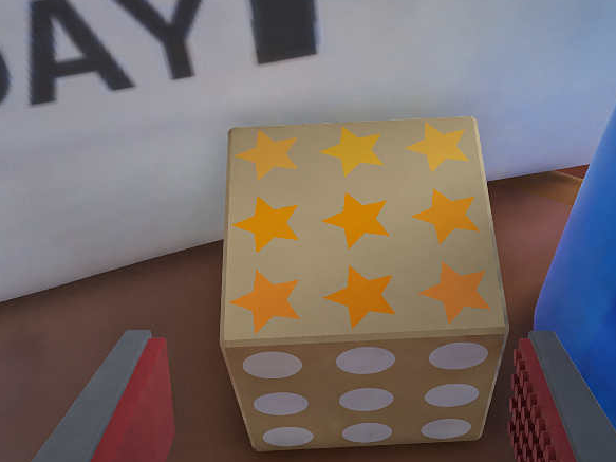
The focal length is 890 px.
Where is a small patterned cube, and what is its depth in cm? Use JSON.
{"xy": [400, 259], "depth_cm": 17.8}
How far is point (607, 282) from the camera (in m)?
0.170
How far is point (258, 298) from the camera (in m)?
0.173
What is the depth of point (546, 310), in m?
0.206
